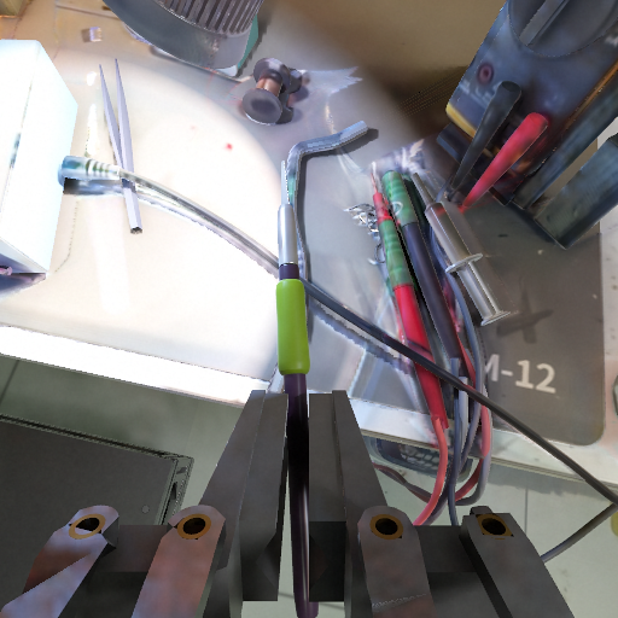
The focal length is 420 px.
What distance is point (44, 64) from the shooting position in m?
0.221

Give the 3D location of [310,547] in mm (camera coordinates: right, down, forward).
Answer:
(0, 57, 100)

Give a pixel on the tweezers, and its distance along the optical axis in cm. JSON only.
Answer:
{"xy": [124, 151], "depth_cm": 24.5}

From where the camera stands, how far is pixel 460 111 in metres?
0.237

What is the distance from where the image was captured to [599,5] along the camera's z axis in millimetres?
170

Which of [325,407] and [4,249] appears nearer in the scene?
[325,407]

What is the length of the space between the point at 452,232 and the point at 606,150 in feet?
0.259

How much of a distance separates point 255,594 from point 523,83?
23.9cm

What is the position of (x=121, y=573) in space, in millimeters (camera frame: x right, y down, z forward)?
(-32, 45, 72)

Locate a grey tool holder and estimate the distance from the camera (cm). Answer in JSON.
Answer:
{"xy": [581, 213], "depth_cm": 23.0}

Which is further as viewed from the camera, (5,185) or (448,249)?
(448,249)

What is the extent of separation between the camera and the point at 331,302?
0.211 meters

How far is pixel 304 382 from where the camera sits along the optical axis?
0.144 m

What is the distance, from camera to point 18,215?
19.8cm

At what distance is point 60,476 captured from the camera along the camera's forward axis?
1.702 feet

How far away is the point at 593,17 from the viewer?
0.174 m

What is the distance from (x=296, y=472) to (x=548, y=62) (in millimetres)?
212

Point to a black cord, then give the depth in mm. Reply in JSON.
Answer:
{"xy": [495, 407], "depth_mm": 211}

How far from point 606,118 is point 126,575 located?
24.2cm

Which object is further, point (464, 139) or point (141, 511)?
point (141, 511)
